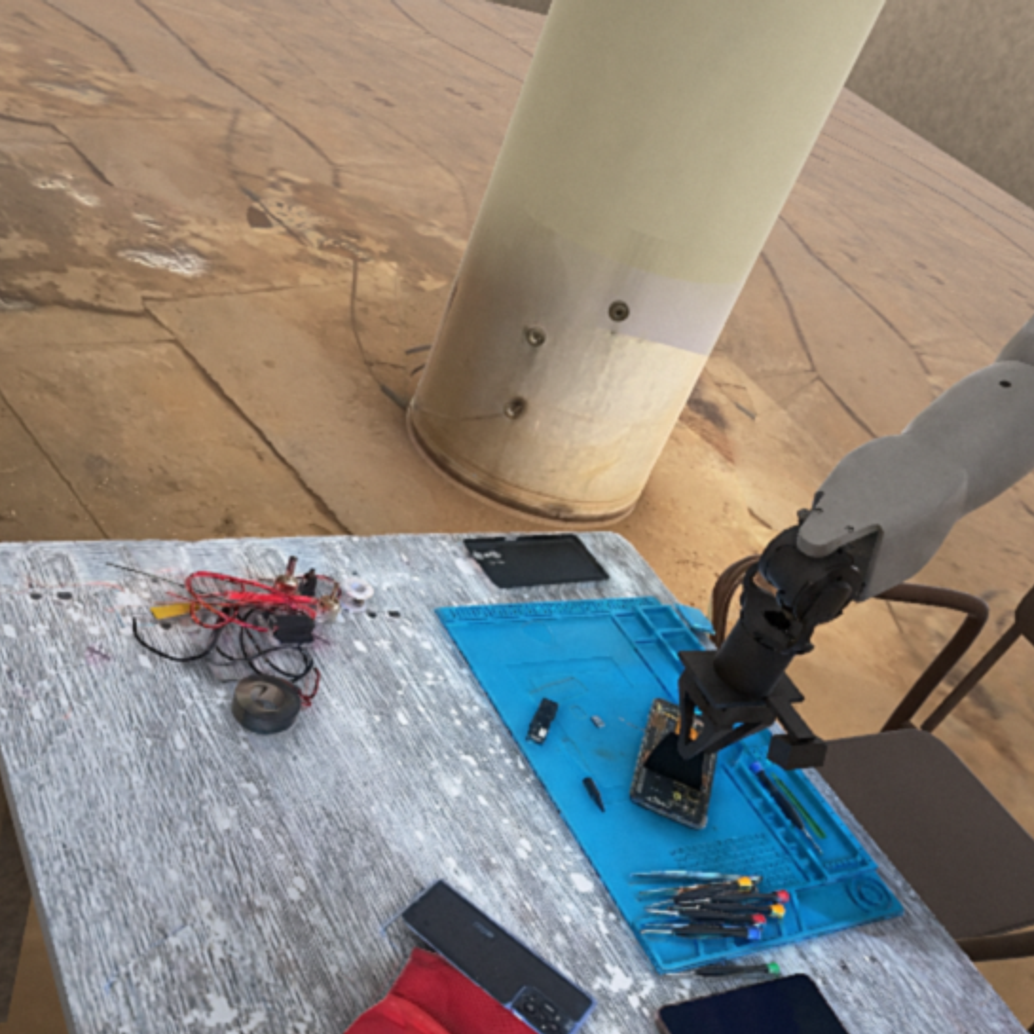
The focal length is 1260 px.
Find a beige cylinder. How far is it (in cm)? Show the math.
Location: (564, 289)
Edge pixels: (497, 158), (745, 281)
Size in the image = √((745 - 497)² + (281 - 158)²) = 277 px
Actual size ≈ 57.8 cm
Distance from the camera = focal length × actual size / size in the image = 1260 × 57.8 / 277 = 262.9 cm
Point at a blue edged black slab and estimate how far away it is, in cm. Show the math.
Location: (515, 979)
Edge pixels: (422, 895), (581, 1026)
Size in the image = √((581 - 422)² + (1026 - 895)²) = 206 px
Actual size ≈ 16.1 cm
Distance from the camera = focal length × actual size / size in the image = 1260 × 16.1 / 206 = 98.5 cm
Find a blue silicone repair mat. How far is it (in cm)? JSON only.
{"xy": [579, 636], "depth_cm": 138.8}
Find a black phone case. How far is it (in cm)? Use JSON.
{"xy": [524, 558], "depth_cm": 147.9}
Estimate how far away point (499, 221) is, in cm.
263.9
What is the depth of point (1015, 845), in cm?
175.8
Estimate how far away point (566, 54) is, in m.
2.422
